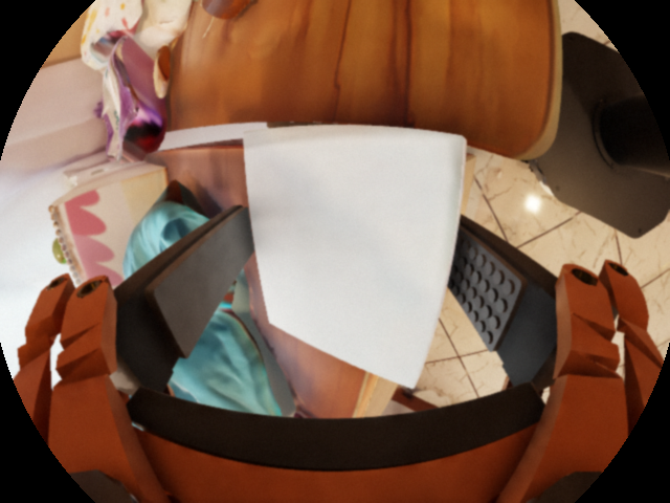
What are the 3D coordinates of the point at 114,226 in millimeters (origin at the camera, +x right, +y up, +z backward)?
(-173, 19, -130)

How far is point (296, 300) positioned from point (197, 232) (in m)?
0.05

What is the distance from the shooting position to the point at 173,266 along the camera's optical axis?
0.05 m

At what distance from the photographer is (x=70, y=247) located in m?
0.10

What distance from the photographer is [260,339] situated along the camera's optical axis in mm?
151

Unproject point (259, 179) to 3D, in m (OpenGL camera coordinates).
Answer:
(-0.028, 0.026, -0.082)

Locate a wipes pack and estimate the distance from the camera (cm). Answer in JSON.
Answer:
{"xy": [138, 72], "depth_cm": 12.6}

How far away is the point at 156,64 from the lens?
138 mm

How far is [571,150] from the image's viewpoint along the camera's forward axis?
329 mm

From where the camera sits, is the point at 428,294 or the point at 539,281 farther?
the point at 428,294

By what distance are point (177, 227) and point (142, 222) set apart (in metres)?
0.04

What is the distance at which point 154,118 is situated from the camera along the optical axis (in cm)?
15.5

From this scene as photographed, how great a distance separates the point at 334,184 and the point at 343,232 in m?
0.01

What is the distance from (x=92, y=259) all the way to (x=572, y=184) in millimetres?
815

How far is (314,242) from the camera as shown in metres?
0.08

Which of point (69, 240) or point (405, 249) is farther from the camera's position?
point (69, 240)

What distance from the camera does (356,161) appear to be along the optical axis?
5.9 centimetres

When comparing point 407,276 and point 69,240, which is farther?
point 69,240
